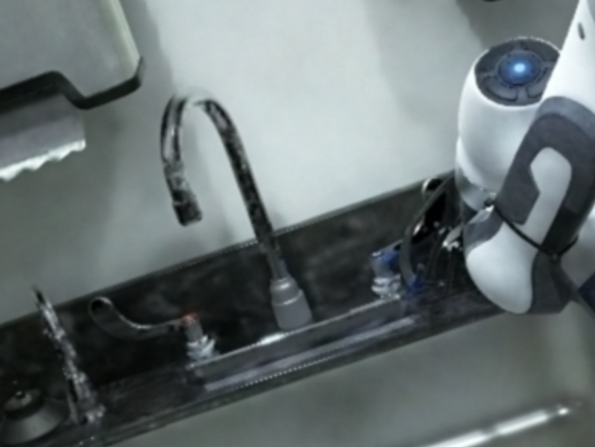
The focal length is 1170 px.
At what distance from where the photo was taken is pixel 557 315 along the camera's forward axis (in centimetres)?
115.8

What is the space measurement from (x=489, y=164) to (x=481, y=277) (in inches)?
4.28

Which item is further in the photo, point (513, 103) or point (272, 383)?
point (272, 383)

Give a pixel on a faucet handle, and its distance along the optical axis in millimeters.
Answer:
(102, 306), 1203 millimeters

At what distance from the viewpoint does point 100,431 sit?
1168 millimetres

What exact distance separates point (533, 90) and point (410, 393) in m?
0.389

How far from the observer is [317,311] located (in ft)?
3.984

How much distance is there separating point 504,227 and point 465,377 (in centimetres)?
34.3

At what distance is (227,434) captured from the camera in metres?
1.174

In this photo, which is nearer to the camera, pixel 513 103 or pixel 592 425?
pixel 513 103

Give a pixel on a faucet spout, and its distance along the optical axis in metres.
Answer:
(174, 111), 1.039 metres

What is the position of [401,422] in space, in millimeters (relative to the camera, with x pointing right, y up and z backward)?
(105, -201, -1186)

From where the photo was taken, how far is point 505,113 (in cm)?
91.4

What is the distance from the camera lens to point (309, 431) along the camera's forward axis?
1.180 m

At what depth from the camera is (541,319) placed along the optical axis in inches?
45.86

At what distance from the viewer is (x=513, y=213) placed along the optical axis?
849mm

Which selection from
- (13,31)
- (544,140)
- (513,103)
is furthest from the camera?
(13,31)

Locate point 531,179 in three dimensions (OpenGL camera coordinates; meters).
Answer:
(0.160, 0.030, -0.808)

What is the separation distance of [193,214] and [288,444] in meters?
0.289
